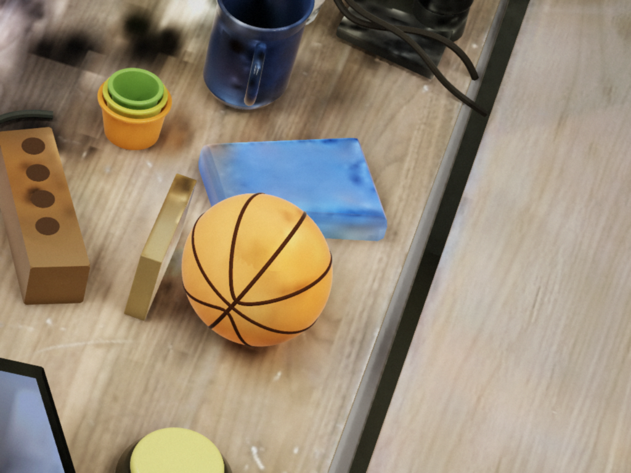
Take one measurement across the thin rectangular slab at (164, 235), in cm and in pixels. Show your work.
Actual span: about 11.8 cm
Endpoints: (130, 315), (189, 178)
Apparent span = sqrt((189 - 130)^2 + (315 - 178)^2) = 149 px
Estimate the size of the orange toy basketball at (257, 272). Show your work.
Actual span: about 11.8 cm
Endpoints: (222, 200), (291, 339)
Apparent span = sqrt((291 - 222)^2 + (339 - 200)^2) = 155 px
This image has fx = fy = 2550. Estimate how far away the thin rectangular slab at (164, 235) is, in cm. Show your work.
Distance = focal length * actual span / apparent span = 2550 * 11.8 / 149 = 201.9 cm
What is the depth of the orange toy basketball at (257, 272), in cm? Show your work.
Distance = focal length * actual span / apparent span = 2550 * 11.8 / 155 = 194.1 cm
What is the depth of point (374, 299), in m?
2.042
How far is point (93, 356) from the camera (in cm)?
195.4
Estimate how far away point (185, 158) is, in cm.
211.3
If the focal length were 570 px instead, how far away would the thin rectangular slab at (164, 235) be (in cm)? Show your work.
Distance = focal length * actual span / apparent span = 570 * 11.8 / 149 = 45.1 cm
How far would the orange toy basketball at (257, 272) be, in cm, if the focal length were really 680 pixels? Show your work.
Distance = focal length * actual span / apparent span = 680 * 11.8 / 155 = 51.8 cm
